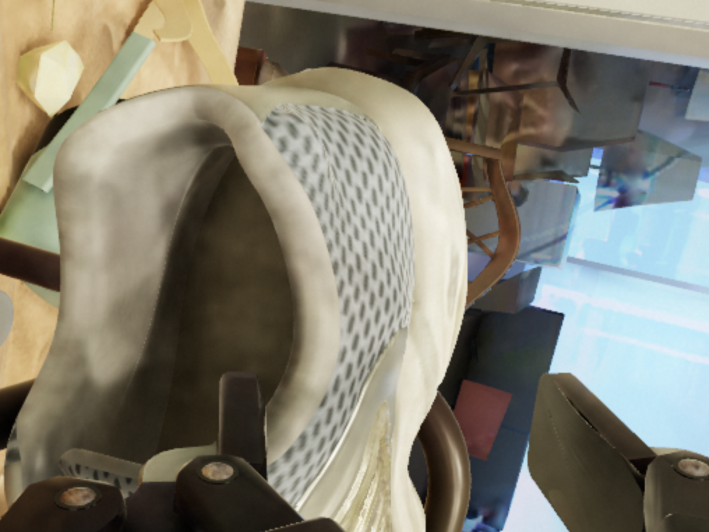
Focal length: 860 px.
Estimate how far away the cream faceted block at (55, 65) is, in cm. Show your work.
Actual size: about 4.8 cm
Edges: (26, 96), (73, 48)
Size in pixels = sqrt((73 - 26)^2 + (96 - 48)^2) = 67 px
Depth = focal length * actual size / size in pixels = 860 * 4.8 / 67 = 61.6 cm
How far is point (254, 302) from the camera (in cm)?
24.7
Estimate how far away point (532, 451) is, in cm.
17.1
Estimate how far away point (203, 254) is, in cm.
24.9
